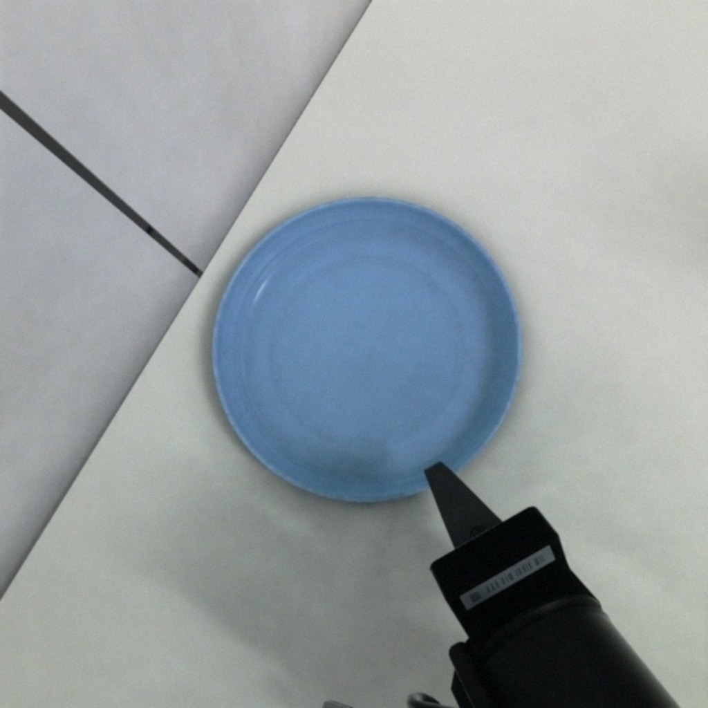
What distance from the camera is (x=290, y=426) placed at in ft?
1.12

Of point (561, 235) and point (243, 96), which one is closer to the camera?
point (243, 96)

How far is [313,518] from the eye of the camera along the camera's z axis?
336 mm

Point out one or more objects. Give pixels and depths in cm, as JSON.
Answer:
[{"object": "blue plate", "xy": [364, 289], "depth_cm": 35.5}]

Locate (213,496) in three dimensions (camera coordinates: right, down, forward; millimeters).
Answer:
(-94, 95, 343)

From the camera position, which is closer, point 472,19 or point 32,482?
point 32,482

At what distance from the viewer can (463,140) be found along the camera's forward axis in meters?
0.37

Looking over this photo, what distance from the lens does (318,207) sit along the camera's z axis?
13.44 inches

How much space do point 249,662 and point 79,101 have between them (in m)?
0.32

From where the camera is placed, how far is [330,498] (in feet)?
1.10

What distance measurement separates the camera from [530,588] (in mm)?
196

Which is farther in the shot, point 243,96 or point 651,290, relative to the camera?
point 651,290

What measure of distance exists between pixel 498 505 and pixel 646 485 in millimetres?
93

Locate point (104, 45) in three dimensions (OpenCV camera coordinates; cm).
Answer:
(-10.3, -12.8, 21.2)

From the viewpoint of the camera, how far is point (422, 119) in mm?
378

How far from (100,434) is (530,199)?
0.35 m

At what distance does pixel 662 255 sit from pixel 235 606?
0.37 meters

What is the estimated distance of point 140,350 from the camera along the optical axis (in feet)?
1.17
